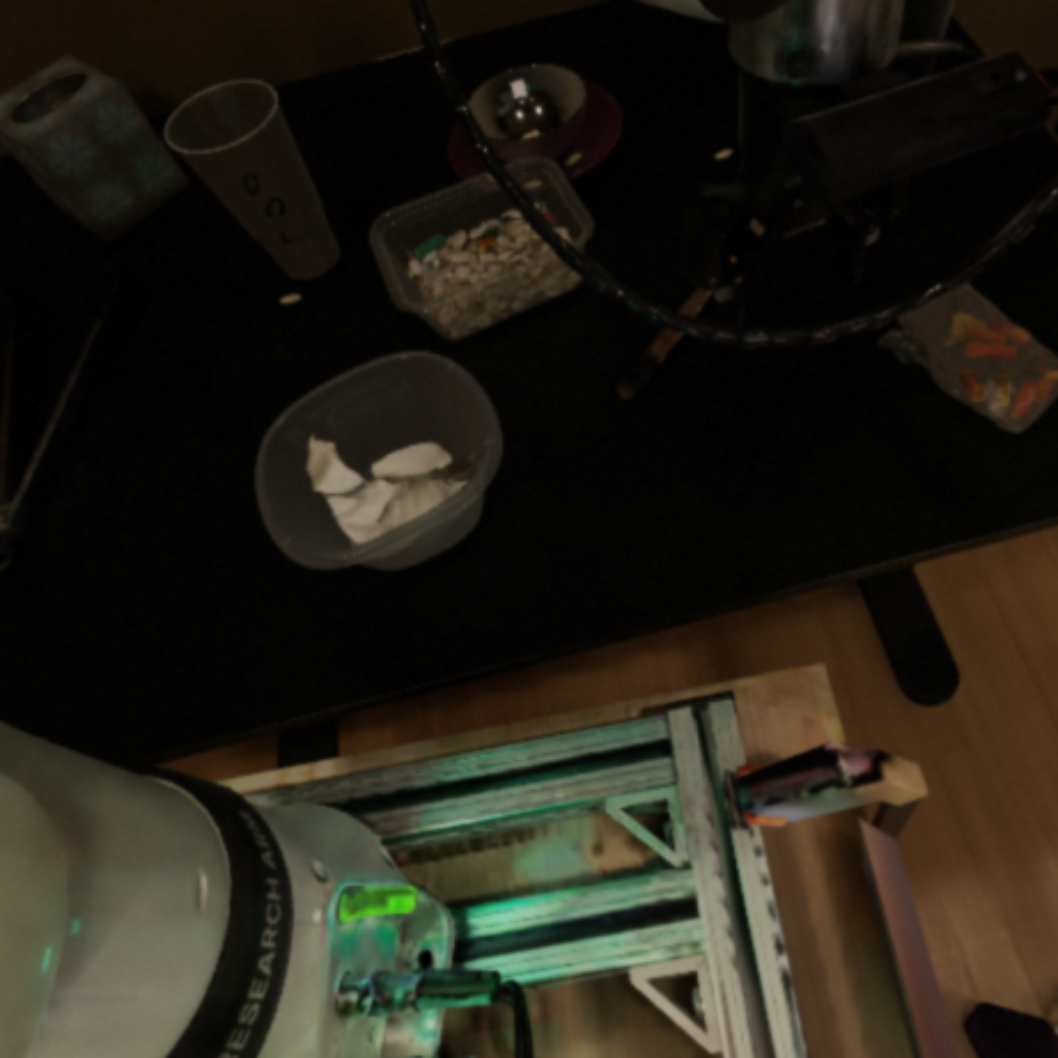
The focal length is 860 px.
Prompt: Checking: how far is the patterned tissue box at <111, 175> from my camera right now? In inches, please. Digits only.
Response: 35.5

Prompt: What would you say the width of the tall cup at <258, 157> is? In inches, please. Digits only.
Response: 3.2

